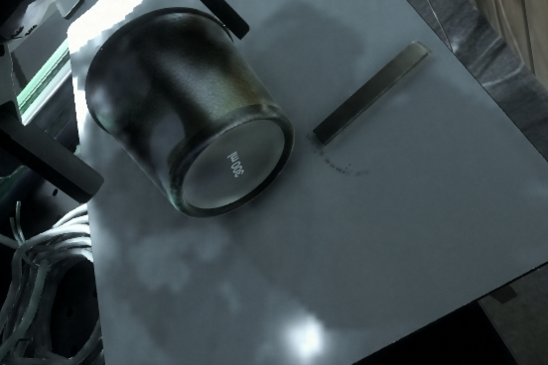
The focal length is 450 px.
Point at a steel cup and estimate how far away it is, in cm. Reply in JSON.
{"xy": [195, 87], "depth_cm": 16.2}
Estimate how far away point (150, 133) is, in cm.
16.2
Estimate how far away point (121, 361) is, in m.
0.199
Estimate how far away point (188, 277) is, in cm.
20.1
